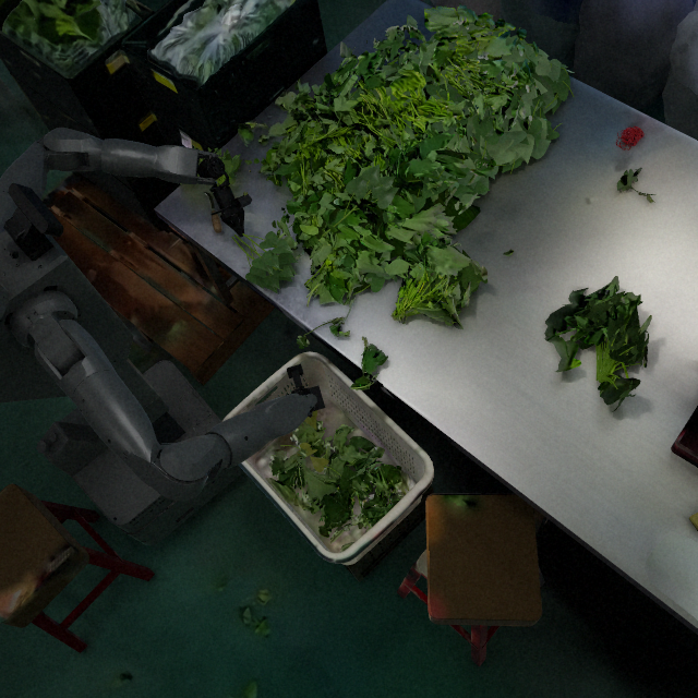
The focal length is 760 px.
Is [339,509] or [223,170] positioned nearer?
[223,170]

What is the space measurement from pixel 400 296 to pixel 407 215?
25.4cm

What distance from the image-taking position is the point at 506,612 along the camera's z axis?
2.023 meters

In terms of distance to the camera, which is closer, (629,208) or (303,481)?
(629,208)

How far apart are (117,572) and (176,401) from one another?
627 millimetres

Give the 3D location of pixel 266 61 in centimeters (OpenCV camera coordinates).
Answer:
(-28.1, -98.1, 260.1)

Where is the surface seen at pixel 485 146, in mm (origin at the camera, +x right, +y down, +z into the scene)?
(423, -626, 2358)

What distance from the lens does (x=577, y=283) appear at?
2241mm

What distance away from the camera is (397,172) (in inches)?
87.26

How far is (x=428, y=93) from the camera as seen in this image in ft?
7.925

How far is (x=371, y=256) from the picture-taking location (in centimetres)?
230.2

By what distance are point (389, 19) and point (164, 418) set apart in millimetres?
1668

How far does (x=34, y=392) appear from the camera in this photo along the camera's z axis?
6.615 feet

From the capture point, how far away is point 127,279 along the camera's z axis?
10.598ft

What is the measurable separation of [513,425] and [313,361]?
0.728 metres

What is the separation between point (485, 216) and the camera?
2.384m

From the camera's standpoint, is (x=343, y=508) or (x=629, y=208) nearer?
(x=629, y=208)
